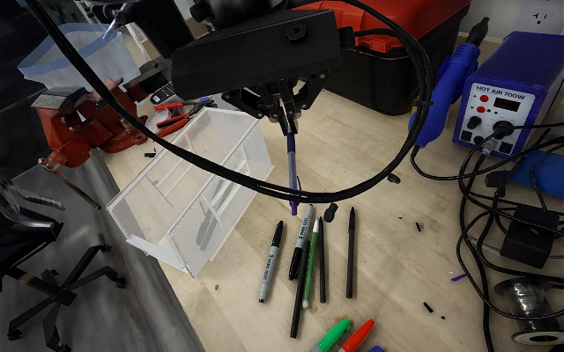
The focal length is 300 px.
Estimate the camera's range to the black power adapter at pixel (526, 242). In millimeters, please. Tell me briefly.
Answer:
It's about 353mm away.
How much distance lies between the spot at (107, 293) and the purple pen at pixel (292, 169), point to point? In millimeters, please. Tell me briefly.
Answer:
approx 1701mm
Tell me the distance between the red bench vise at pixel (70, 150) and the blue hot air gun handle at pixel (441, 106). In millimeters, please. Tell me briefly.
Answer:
Around 788mm.
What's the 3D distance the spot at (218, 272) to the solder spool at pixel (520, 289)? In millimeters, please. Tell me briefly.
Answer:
Around 394mm.
